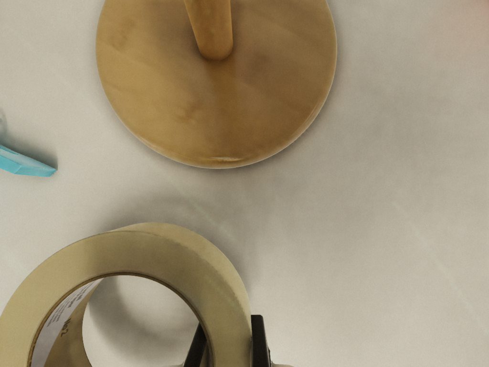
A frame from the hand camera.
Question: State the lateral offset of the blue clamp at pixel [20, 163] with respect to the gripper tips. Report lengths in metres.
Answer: left: 0.131 meters

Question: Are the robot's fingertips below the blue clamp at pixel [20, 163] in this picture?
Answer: yes

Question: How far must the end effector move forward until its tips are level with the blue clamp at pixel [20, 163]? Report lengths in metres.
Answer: approx. 0.010 meters

